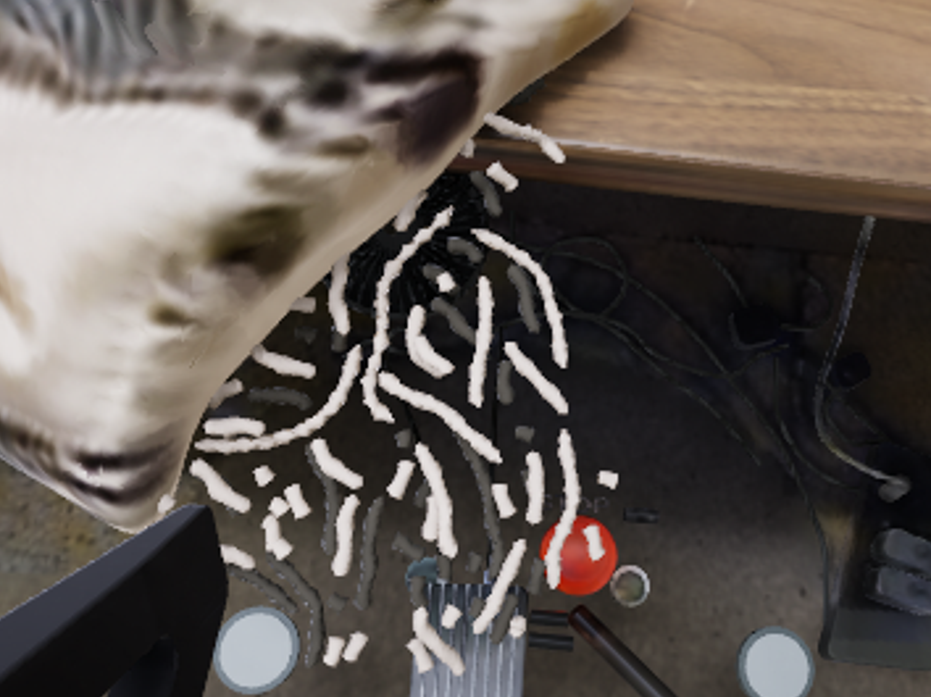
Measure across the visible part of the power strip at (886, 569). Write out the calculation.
Real size ≈ 24.7 cm
Edges: (876, 665), (901, 447)
Apparent size = √((901 - 876)² + (665 - 447)²) = 219 px
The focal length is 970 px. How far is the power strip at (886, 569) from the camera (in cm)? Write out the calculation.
Depth = focal length · real size / apparent size = 970 · 24.7 / 219 = 109.4 cm
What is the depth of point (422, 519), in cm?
108.4
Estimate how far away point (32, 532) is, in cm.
102.5
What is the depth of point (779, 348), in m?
1.205
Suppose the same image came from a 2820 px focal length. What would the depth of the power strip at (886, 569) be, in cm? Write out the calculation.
Depth = focal length · real size / apparent size = 2820 · 24.7 / 219 = 318.1 cm
